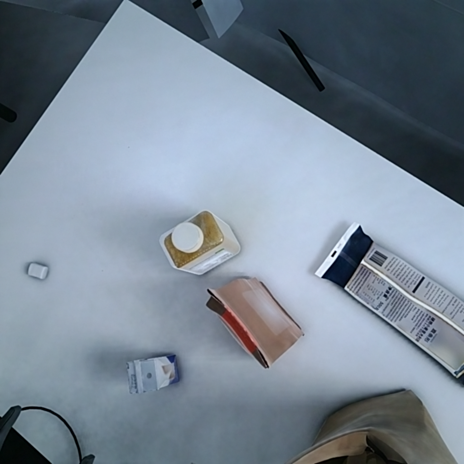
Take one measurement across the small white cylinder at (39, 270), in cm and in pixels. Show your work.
Actual span ≈ 3.0 cm
Opposite edges: (29, 268), (47, 273)
Apparent span = √((47 - 29)² + (273 - 268)²) = 19 px
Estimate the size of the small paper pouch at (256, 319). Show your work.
Actual span ≈ 11.9 cm
Opposite edges: (226, 285), (285, 352)
Apparent span = √((285 - 226)² + (352 - 285)²) = 89 px
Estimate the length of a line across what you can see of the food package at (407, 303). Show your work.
Actual span ≈ 8.6 cm
Opposite edges: (392, 325), (427, 277)
Apparent span = √((427 - 392)² + (325 - 277)²) = 59 px
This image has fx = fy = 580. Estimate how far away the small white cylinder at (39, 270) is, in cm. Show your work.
Distance = focal length × actual span / apparent span = 580 × 3.0 / 19 = 91.6 cm
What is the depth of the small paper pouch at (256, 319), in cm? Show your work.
Distance = focal length × actual span / apparent span = 580 × 11.9 / 89 = 77.6 cm
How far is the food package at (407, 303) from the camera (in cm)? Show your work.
Distance = focal length × actual span / apparent span = 580 × 8.6 / 59 = 84.5 cm
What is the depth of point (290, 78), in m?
1.729
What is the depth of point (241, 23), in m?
1.786
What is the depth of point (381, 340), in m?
0.856
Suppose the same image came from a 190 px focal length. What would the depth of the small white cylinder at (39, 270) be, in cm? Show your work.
Distance = focal length × actual span / apparent span = 190 × 3.0 / 19 = 30.0 cm
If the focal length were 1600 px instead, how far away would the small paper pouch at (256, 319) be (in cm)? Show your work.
Distance = focal length × actual span / apparent span = 1600 × 11.9 / 89 = 213.9 cm
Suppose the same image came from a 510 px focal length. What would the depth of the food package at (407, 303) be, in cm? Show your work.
Distance = focal length × actual span / apparent span = 510 × 8.6 / 59 = 74.3 cm
